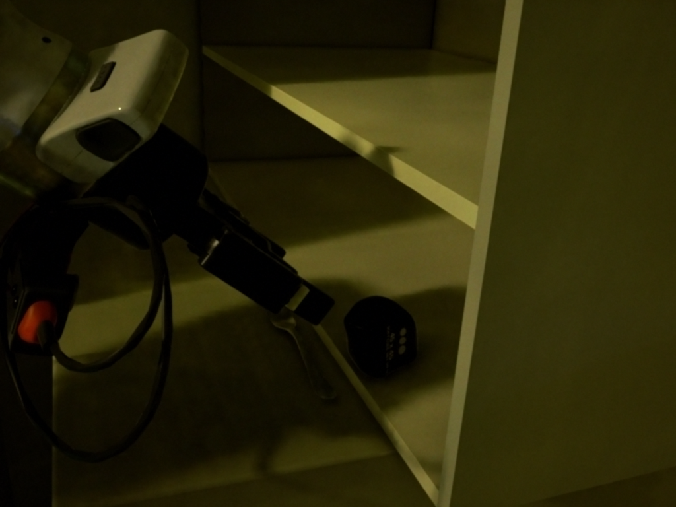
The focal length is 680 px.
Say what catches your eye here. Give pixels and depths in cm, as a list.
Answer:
- fork [288, 324]: 62.2 cm

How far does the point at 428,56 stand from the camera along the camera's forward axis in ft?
3.418

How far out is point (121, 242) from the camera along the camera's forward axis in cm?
79.4

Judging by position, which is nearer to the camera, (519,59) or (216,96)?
(519,59)

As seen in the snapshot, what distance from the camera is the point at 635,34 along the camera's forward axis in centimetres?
32.4

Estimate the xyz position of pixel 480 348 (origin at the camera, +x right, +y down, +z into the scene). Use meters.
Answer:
(0.076, 0.051, 0.365)

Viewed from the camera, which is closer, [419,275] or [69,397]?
[69,397]

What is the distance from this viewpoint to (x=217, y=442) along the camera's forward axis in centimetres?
46.5

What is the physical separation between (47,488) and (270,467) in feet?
3.224

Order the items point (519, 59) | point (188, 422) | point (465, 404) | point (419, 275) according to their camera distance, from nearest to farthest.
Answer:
point (519, 59)
point (465, 404)
point (188, 422)
point (419, 275)

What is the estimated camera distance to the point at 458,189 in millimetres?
372

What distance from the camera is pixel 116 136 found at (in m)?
0.340

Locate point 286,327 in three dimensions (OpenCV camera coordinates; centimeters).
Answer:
(-4.6, 6.7, 61.4)

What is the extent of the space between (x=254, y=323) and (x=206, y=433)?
16.9 cm

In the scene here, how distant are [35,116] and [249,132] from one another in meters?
0.783

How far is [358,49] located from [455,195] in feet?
2.560

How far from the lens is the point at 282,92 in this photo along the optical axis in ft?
2.133

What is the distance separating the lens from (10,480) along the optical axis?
1213 mm
